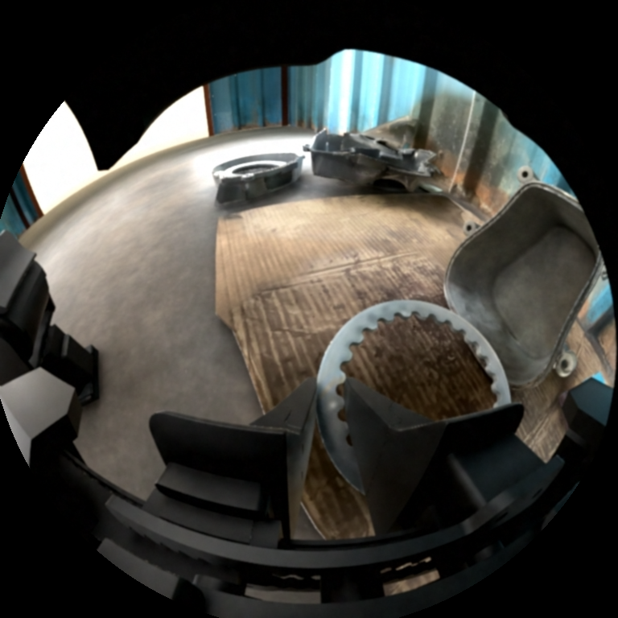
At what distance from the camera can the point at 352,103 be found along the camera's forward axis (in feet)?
2.165

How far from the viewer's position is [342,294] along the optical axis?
0.201 m

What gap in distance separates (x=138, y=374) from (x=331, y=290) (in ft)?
0.652

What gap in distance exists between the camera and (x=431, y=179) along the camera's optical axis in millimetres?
511

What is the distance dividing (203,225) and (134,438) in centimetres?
30.2

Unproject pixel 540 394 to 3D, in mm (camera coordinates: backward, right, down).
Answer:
(-128, 243, 90)

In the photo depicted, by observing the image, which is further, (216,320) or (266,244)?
(266,244)

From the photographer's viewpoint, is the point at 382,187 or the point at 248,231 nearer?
the point at 248,231

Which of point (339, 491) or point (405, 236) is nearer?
point (339, 491)

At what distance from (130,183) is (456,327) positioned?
1.129 meters

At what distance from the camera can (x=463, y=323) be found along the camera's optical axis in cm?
12.8

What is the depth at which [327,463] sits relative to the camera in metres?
0.114

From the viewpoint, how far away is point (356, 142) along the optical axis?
42.6cm

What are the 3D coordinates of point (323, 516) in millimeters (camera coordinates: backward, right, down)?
(-90, 8, 122)

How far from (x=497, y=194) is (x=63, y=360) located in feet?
2.470

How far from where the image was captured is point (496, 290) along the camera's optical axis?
0.198 meters

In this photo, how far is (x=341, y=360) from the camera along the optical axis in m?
0.113
